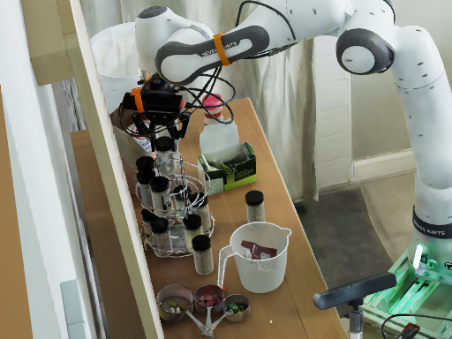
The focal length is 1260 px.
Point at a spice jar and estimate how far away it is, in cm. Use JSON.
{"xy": [161, 224], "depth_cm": 294.0}
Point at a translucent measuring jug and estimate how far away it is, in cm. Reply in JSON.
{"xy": [267, 237], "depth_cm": 291.1}
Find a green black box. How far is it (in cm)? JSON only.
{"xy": [223, 140], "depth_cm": 317.0}
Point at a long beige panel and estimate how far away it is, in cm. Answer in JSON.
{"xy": [54, 48], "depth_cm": 176.2}
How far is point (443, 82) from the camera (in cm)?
266.4
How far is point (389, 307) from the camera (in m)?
2.957
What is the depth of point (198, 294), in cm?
287.3
